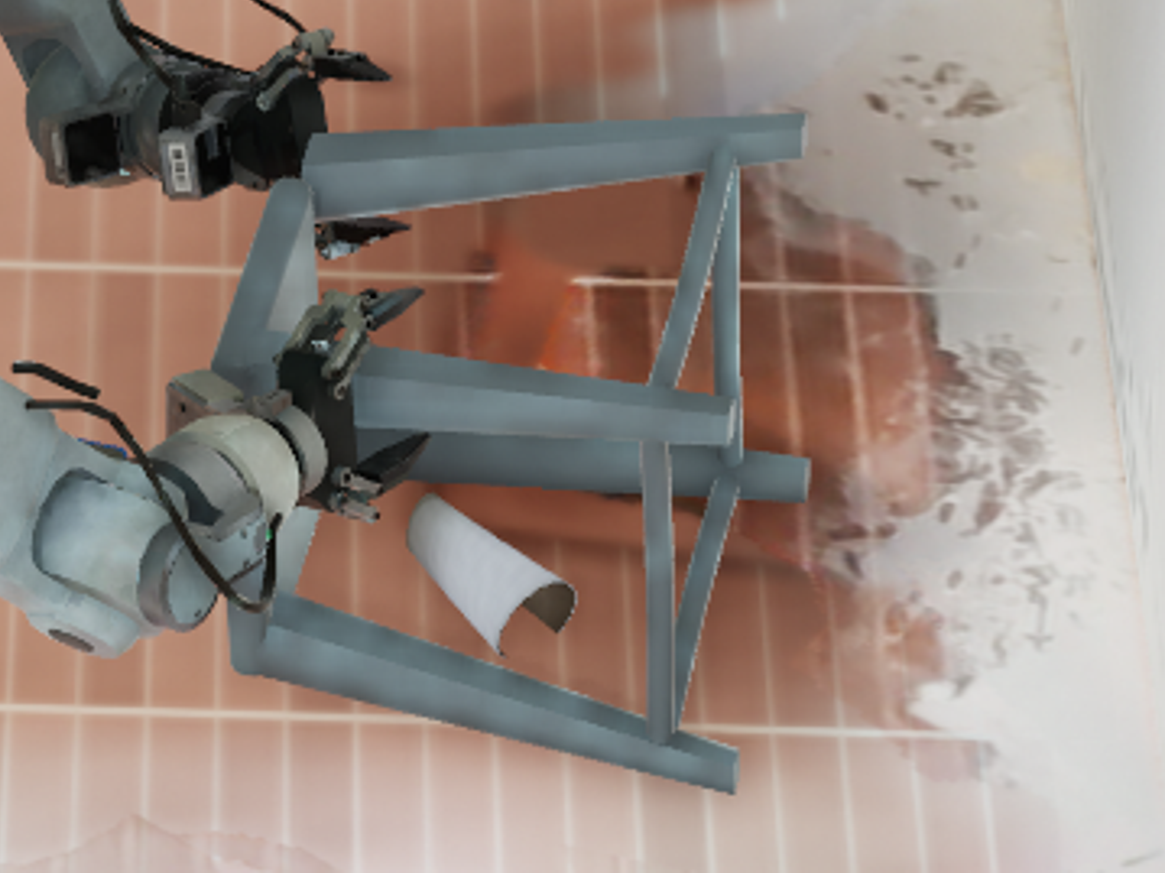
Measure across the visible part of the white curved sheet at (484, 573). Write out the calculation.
Physical size: about 4.7 cm
Edge pixels: (460, 609), (506, 542)
Size in pixels = sqrt((506 - 460)^2 + (609 - 542)^2) = 81 px
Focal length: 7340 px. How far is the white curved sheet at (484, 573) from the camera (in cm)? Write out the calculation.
Distance = focal length * physical size / size in pixels = 7340 * 4.7 / 81 = 425.9 cm
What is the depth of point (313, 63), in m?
4.273
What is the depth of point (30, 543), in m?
3.830
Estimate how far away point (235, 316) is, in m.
4.136
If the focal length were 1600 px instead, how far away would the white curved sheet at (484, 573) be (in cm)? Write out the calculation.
Distance = focal length * physical size / size in pixels = 1600 * 4.7 / 81 = 92.8 cm
